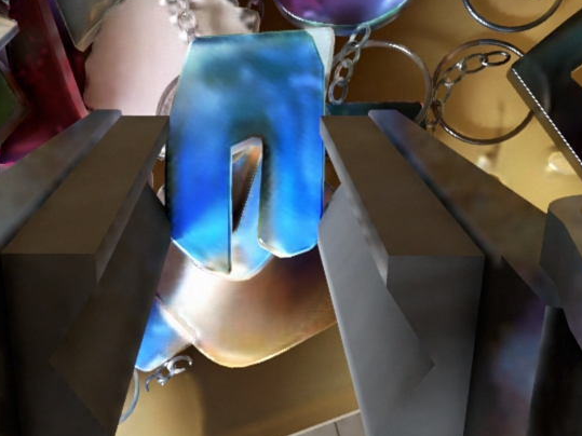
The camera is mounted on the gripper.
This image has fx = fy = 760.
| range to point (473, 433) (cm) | 6.3 |
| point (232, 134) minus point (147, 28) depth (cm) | -6.7 |
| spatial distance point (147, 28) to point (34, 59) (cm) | 2.9 |
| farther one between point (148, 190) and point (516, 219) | point (148, 190) |
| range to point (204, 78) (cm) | 12.1 |
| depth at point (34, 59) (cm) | 18.1 |
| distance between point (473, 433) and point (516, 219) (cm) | 1.8 |
